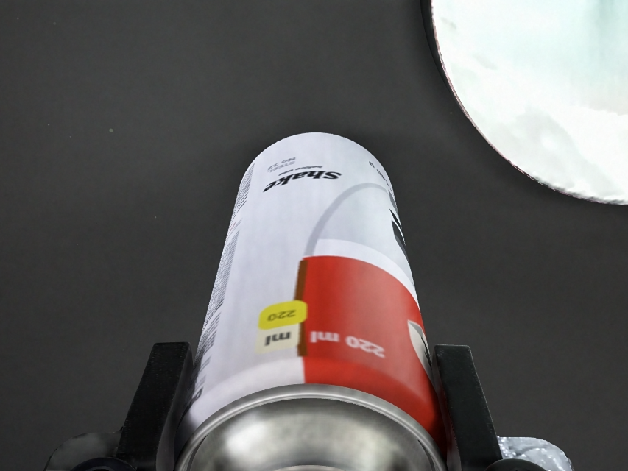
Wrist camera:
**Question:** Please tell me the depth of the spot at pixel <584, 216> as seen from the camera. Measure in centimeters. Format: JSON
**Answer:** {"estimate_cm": 29.2}

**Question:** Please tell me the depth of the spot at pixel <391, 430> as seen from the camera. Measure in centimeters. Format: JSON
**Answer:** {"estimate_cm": 13.5}

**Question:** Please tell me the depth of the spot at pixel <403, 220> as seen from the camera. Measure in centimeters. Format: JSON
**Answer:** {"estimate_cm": 29.4}

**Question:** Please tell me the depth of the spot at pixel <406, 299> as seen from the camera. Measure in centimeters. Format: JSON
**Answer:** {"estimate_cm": 17.6}

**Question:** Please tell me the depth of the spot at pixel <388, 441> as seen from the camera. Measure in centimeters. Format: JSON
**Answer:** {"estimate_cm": 13.4}

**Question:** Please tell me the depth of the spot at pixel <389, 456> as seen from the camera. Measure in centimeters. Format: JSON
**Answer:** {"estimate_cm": 13.3}

